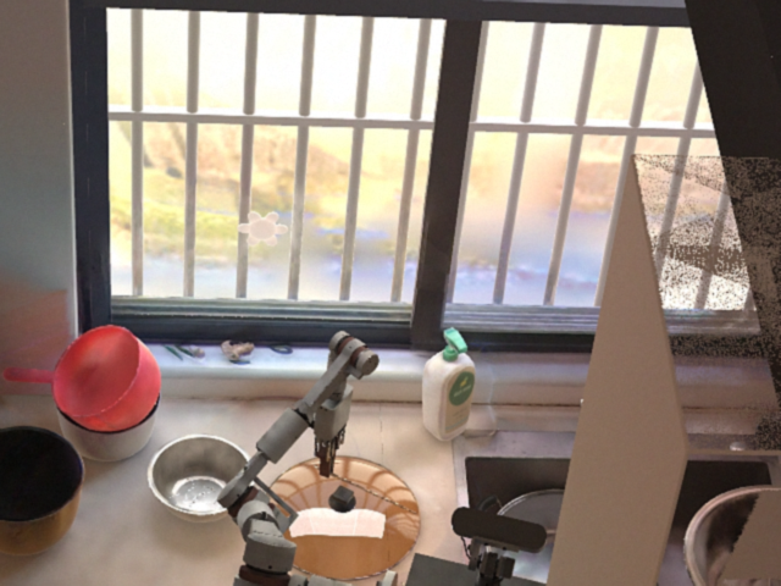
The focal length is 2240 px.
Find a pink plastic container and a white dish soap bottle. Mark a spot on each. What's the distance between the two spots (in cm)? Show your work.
Pink plastic container: at (99, 394), depth ≈ 449.1 cm
White dish soap bottle: at (442, 387), depth ≈ 443.9 cm
Gap across the image ≈ 68.7 cm
Depth gap = 449.1 - 443.9 = 5.2 cm
Total distance = √(gap across the image² + depth gap²) = √(68.7² + 5.2²) = 68.9 cm
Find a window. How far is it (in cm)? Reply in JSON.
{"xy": [139, 310], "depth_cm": 458.5}
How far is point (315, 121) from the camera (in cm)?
437.0
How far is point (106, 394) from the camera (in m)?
4.482
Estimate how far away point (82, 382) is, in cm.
449.3
